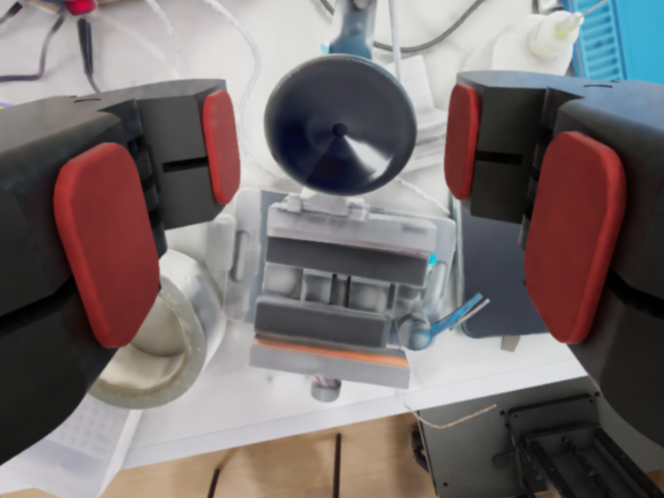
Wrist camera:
Q: Give me the range from the camera to the grey phone fixture seen at (333, 289).
A: Roughly 289 millimeters.
Q: Give me the range from the camera to point (593, 231).
A: Roughly 65 millimeters.
Q: Give me the range from the camera to the white cable seen at (239, 128).
A: Roughly 275 millimeters.
Q: Give me the range from the camera to the dark grey cable seen at (458, 24).
A: Roughly 283 millimeters.
